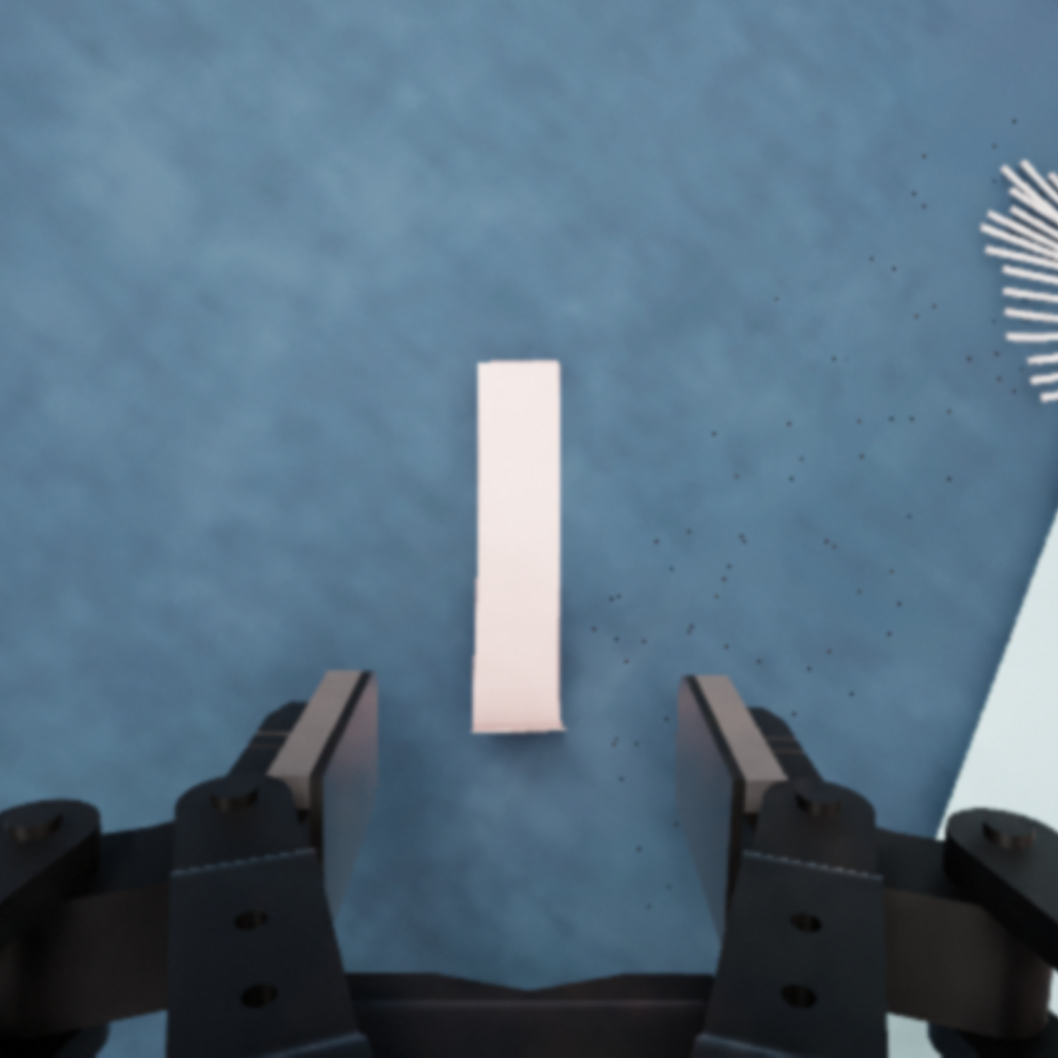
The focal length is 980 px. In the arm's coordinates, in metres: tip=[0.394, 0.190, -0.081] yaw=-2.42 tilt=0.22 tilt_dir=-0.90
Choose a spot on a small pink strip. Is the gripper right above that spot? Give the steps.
Small pink strip: pixel (523, 614)
Where the gripper would land: (526, 730)
Gap right in the picture: about 0.000 m
Gap up in the picture: about 0.018 m
Picture right, in the arm's axes = (cos(yaw), sin(yaw)) = (cos(-2.42), sin(-2.42)) = (-0.751, -0.661)
Picture up, in the arm's axes = (-sin(yaw), cos(yaw)) = (0.661, -0.751)
Move = gap right * picture right + gap up * picture up = 0.000 * (-0.751, -0.661) + 0.018 * (0.661, -0.751) = (0.012, -0.014) m
New position = tip + move = (0.394, 0.190) + (0.012, -0.014) = (0.406, 0.176) m
Length of the move = sqrt(0.012^2 + (-0.014)^2) = 0.018 m
Lined up (within 0.02 m)? 0.018 < 0.02, so yes
